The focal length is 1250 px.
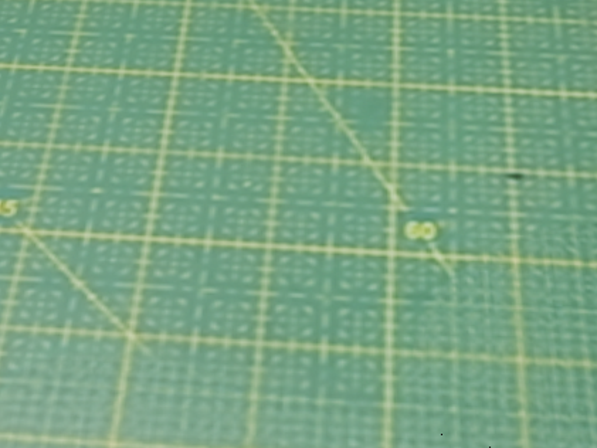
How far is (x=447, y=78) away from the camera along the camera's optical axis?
29.7 cm

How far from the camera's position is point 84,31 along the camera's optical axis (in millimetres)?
304

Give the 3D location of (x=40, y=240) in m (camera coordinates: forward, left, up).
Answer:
(0.260, 0.054, -0.003)

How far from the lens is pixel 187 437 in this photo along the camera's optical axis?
0.752 feet

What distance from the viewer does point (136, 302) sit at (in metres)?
0.250

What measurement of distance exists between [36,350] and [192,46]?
94 millimetres

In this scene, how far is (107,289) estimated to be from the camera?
0.252m

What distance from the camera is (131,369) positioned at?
0.785 feet

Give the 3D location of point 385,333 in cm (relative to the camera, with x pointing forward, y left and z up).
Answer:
(24.7, -1.7, -2.2)

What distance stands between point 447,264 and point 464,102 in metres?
0.049

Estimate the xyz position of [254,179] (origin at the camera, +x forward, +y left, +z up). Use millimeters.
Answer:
(274, 10, 10)

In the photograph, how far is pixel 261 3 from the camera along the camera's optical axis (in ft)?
1.027

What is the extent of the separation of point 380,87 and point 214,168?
0.046m

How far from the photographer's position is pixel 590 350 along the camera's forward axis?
24.6 centimetres

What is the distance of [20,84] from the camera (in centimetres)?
29.2
